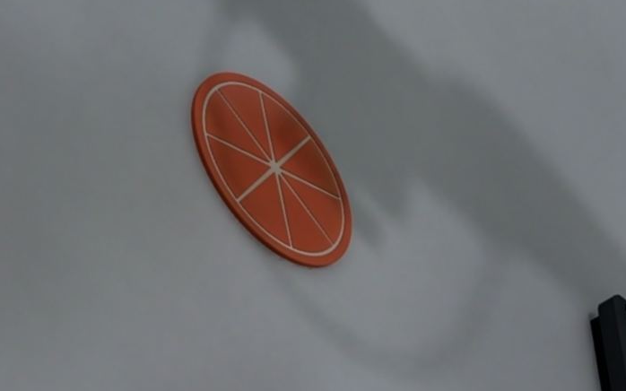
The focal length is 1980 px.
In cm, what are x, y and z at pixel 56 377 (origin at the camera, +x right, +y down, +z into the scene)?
(-9.1, 6.4, 69.4)

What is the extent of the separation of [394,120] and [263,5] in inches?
3.69

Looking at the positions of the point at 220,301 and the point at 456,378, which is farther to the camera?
the point at 456,378

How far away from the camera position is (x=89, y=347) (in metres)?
0.717

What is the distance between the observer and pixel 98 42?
2.713 ft

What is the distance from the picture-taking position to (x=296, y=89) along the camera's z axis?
93.6cm

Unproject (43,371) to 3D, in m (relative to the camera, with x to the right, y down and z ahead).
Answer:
(-0.095, 0.062, 0.691)

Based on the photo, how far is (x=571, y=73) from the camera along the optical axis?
47.44 inches

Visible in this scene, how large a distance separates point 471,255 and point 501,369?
0.066 m

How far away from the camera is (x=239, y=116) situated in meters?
0.876

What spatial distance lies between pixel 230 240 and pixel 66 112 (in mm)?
92

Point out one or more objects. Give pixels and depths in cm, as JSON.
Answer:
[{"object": "orange coaster", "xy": [306, 198], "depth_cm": 88.3}]

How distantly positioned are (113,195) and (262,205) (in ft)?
0.306

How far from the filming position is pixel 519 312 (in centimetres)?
98.9

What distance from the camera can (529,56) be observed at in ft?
3.839

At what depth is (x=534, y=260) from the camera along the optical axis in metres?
1.033

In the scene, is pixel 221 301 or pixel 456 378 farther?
pixel 456 378
